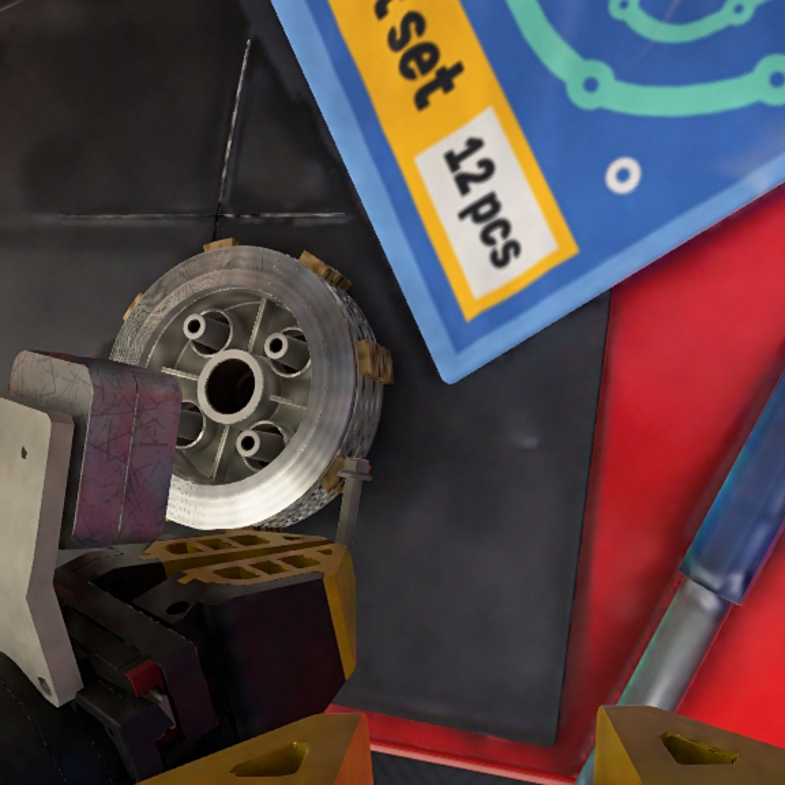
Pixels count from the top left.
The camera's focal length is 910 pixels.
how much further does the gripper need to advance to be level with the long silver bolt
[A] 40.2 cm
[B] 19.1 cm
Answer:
B
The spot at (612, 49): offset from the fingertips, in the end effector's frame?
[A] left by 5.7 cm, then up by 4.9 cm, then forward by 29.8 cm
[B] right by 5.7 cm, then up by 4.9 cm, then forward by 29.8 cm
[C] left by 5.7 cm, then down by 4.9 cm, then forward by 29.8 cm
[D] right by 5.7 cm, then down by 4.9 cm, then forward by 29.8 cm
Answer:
B
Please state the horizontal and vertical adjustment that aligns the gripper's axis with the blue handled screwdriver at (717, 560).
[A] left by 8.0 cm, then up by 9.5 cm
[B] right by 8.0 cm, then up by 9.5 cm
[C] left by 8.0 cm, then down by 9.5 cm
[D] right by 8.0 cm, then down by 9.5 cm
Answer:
D
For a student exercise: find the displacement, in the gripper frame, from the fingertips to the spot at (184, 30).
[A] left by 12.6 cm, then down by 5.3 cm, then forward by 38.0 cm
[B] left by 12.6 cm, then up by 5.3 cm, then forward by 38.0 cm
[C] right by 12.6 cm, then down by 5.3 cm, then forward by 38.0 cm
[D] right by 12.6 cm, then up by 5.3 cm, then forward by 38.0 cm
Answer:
B
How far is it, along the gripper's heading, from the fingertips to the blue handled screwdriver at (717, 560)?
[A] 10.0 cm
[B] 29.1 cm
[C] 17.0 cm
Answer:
C
